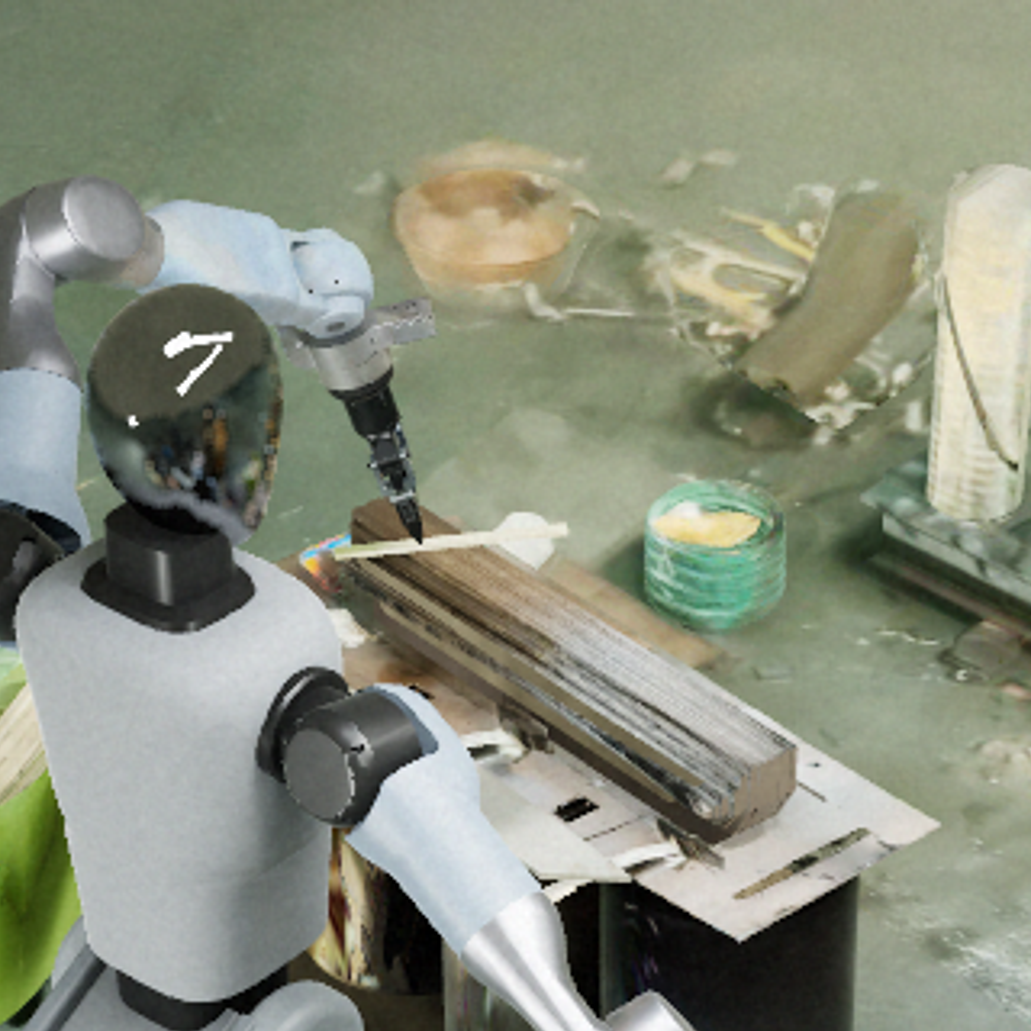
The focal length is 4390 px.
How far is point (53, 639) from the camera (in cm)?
366.2
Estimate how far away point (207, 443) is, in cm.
356.7
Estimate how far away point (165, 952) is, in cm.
379.1
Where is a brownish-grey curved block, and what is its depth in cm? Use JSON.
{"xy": [865, 230], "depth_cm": 602.0}
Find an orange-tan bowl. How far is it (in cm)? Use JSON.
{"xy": [452, 233], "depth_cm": 639.0}
